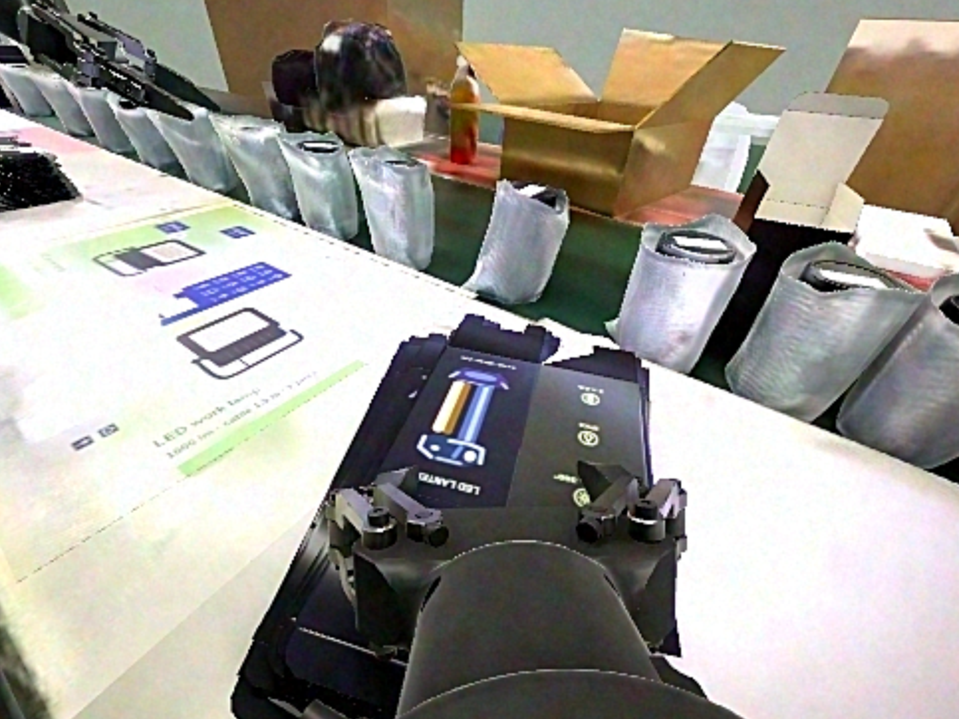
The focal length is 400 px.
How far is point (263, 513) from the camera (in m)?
0.243
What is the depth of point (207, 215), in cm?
61.5
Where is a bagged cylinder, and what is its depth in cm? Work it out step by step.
Position in the image: (392, 175)
Endpoints: (367, 215), (432, 197)
Apparent size = √((432 − 367)² + (215 − 197)²) = 67 px
Physical size ≈ 8.3 cm
Distance from the camera = focal length × physical size / apparent size = 400 × 8.3 / 67 = 49.6 cm
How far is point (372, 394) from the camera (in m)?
0.330
